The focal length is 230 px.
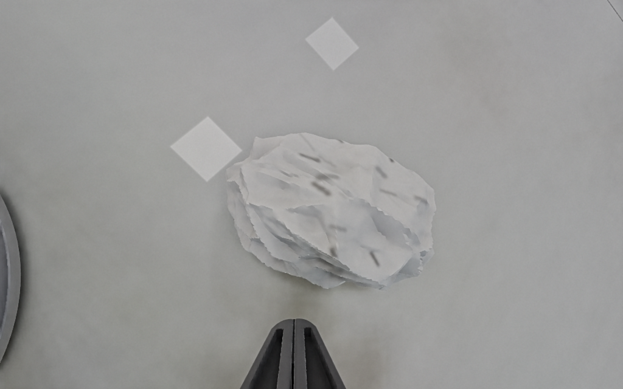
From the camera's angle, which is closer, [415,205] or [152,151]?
[415,205]

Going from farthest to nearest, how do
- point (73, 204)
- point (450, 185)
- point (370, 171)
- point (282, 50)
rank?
1. point (450, 185)
2. point (282, 50)
3. point (73, 204)
4. point (370, 171)

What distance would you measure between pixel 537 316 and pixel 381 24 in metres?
0.29

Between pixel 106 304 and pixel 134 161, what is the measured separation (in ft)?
0.28

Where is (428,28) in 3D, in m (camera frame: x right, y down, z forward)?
(0.106, -0.151, 0.212)

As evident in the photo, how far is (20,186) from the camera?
13.2cm

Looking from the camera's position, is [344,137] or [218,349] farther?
[344,137]

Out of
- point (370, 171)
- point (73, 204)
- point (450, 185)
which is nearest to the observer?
point (370, 171)

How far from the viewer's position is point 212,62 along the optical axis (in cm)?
16.4

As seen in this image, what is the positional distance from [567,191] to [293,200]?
0.29 meters

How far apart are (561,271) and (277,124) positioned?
293 millimetres

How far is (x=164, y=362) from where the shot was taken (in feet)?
0.46

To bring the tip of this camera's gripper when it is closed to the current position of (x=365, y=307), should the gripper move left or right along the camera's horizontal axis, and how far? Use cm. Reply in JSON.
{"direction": "right", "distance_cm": 4.6}

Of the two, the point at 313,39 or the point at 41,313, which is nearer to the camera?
the point at 41,313

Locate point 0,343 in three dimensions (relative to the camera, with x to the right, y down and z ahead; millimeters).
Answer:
(-157, 75, 118)

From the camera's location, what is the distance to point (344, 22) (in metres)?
0.19

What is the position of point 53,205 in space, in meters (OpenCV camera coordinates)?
(-0.149, 0.006, 0.135)

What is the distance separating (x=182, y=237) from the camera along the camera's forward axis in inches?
5.86

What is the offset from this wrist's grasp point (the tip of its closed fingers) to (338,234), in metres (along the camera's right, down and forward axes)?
(0.017, -0.035, 0.008)

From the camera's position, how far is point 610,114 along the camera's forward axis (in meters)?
0.26

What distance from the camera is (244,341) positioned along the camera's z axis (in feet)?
0.50

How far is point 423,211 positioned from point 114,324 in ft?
0.61

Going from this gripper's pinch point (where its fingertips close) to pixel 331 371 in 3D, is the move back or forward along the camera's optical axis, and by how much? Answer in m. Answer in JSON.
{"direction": "back", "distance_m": 0.031}

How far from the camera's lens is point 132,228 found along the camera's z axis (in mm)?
143

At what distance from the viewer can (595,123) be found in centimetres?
25.3

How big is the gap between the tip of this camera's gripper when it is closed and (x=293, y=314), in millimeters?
79

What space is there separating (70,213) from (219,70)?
128 mm
